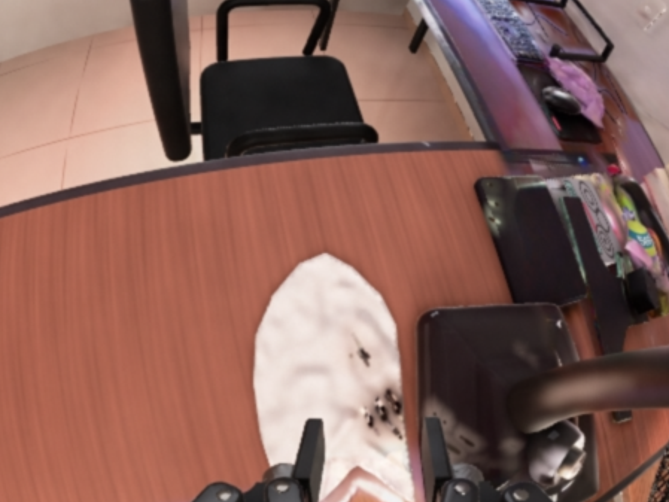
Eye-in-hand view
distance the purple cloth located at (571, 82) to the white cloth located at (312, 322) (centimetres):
90
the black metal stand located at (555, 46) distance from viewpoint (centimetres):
86
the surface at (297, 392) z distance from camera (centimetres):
47
